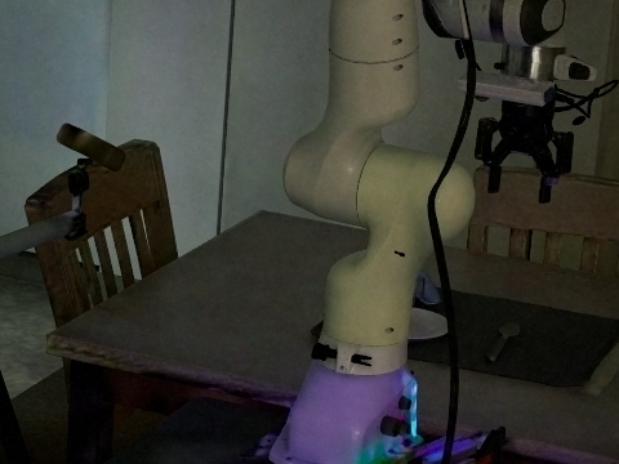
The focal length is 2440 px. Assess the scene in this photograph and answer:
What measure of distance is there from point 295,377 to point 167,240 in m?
0.698

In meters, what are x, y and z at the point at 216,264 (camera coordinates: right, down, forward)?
(-0.151, 0.053, 3.946)

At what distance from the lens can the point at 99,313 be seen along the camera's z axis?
368.6 cm

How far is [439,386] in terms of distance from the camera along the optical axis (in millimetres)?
3489

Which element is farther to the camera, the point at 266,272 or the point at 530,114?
the point at 266,272

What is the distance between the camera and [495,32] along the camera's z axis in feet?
10.845

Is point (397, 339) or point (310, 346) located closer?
point (397, 339)

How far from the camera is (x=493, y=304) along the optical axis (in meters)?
3.837

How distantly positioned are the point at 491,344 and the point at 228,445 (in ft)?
1.779

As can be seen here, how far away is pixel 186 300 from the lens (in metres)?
3.768

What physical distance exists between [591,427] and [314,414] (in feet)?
1.668

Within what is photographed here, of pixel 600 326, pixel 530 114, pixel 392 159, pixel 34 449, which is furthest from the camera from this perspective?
pixel 34 449

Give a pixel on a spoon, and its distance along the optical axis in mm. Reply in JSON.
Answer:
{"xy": [495, 349], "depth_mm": 3611}

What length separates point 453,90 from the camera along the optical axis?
538.3 cm

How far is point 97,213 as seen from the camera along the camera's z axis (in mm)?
3921

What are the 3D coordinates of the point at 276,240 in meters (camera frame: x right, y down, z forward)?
(-0.055, 0.014, 4.091)

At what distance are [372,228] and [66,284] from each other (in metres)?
0.878

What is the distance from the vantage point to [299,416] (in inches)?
120.16
